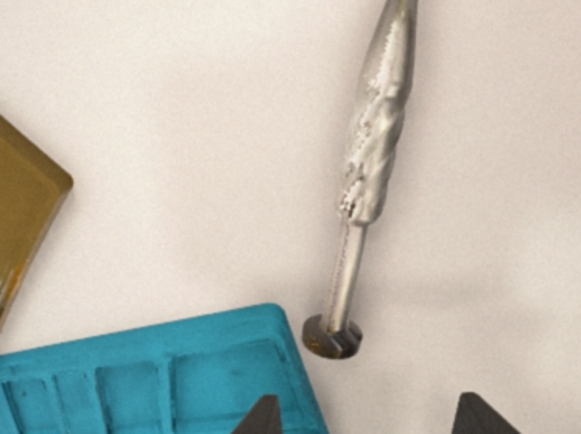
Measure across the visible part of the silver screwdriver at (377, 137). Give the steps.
Real span ≈ 1.3 cm
Endpoints: (347, 131), (396, 142)
Span in pixels = sqrt((396 - 347)^2 + (142 - 131)^2) = 50 px
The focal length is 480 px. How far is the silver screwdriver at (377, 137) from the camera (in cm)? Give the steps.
Depth = focal length * real span / span in pixels = 480 * 1.3 / 50 = 12.5 cm
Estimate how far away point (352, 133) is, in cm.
11.7
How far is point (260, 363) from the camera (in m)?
0.167
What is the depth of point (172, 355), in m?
0.160
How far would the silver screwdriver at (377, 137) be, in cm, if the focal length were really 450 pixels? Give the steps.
Depth = focal length * real span / span in pixels = 450 * 1.3 / 50 = 11.7 cm
